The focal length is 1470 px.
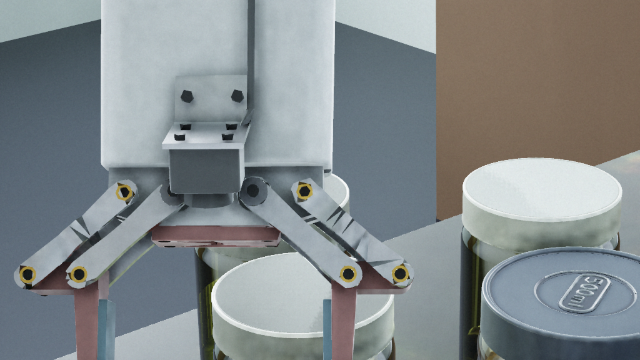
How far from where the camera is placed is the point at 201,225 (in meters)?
0.53

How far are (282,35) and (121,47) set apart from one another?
0.192 feet

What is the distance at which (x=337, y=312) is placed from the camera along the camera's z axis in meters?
0.53

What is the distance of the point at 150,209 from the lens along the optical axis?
528 mm

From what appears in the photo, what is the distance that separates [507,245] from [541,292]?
0.06 m

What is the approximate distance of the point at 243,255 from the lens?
26.91 inches

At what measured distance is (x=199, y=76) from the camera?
52.7cm

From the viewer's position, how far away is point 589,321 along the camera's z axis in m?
0.60

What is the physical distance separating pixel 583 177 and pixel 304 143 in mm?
235

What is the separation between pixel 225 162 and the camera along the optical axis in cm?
49.4

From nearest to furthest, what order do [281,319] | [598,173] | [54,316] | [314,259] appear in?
[314,259]
[281,319]
[598,173]
[54,316]

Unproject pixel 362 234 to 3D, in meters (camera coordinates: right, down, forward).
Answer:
(0.015, 0.019, 0.525)

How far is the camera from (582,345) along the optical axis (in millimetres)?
589

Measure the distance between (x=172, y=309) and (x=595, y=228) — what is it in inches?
71.25

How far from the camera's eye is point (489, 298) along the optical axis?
622 mm

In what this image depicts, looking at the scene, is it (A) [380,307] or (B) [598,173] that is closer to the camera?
(A) [380,307]

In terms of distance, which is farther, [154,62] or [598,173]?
[598,173]

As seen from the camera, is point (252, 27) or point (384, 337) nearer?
point (252, 27)

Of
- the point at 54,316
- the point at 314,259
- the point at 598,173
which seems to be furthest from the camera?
the point at 54,316

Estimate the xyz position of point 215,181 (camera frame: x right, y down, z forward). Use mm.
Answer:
(-35, 1, 496)

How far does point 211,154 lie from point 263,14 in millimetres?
67

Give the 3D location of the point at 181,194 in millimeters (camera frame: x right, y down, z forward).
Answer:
(-50, 5, 528)

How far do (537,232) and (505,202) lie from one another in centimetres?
2.4
